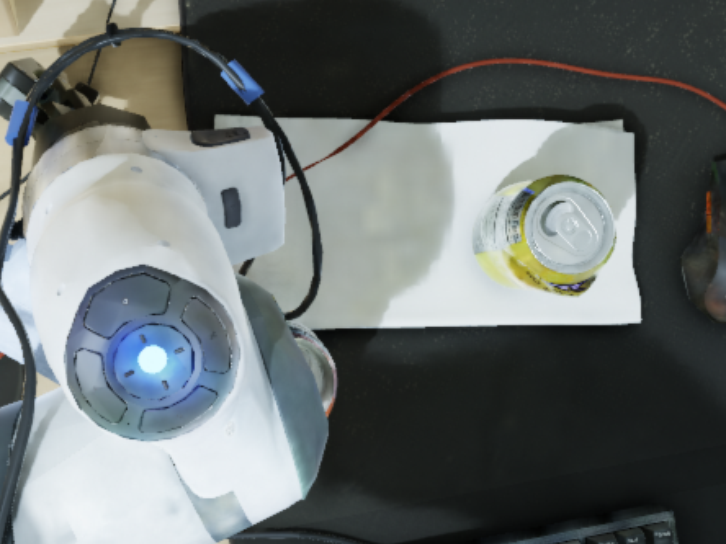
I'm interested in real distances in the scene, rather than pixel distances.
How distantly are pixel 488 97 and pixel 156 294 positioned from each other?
433mm

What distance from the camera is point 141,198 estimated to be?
55.3 centimetres

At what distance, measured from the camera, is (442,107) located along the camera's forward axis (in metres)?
0.877

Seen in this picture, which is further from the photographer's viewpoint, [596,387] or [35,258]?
[596,387]

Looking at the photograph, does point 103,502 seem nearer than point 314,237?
Yes

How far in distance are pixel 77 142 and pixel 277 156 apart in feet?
0.327

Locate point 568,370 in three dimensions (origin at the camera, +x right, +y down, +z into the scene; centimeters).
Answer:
(13.8, 6.6, 88.6)

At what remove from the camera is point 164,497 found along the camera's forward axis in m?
0.571

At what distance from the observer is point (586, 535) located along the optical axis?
0.854m

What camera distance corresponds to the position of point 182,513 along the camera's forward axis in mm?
578

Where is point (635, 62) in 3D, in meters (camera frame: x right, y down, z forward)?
(0.188, -0.145, 0.905)

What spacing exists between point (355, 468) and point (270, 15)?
300 millimetres

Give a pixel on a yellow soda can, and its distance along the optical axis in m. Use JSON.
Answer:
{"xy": [546, 250], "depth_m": 0.764}

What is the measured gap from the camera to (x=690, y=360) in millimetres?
903

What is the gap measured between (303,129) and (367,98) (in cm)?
5.2

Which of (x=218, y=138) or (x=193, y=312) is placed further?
(x=218, y=138)

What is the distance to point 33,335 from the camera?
0.680 m

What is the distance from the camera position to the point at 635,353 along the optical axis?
896mm
